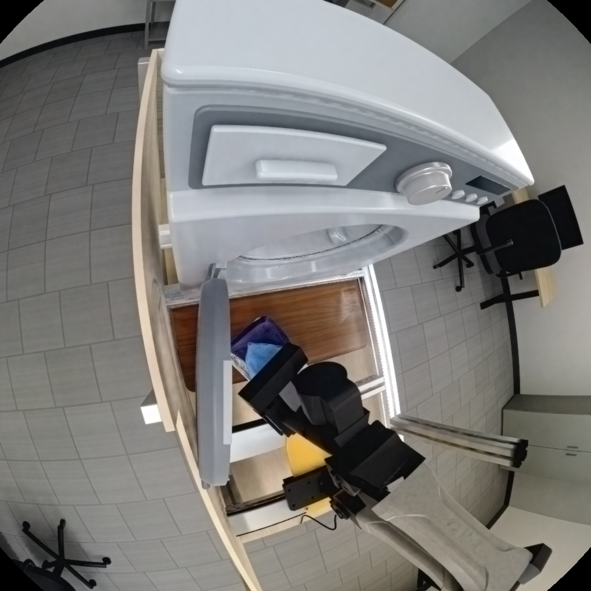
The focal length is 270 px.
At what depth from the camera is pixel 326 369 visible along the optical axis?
281 millimetres

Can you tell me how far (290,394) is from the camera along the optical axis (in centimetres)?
31.3

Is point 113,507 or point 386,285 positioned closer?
point 113,507

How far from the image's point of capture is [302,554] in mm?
1250

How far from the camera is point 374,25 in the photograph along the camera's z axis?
5.17 inches

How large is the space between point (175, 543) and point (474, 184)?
6.529ft

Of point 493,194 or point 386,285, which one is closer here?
point 493,194

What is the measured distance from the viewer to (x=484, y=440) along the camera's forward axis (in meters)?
0.357

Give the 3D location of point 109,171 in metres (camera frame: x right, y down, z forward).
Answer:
(-1.110, -0.744, 1.210)

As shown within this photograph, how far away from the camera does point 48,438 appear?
2.807 feet

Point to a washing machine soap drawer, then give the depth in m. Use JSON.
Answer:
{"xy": [299, 147], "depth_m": 0.124}

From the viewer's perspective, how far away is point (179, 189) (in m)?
0.148

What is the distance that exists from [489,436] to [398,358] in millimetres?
1466

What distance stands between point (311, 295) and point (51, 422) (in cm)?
152.9

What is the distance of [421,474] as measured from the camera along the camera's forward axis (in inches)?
7.84

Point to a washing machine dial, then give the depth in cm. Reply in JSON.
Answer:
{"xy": [427, 179], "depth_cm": 16.7}

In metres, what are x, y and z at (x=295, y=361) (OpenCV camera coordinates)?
(0.000, 0.078, 0.312)

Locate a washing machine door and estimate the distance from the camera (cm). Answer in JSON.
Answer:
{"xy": [216, 403], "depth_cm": 18.3}

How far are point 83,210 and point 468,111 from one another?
5.552 feet

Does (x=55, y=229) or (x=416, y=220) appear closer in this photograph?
(x=416, y=220)
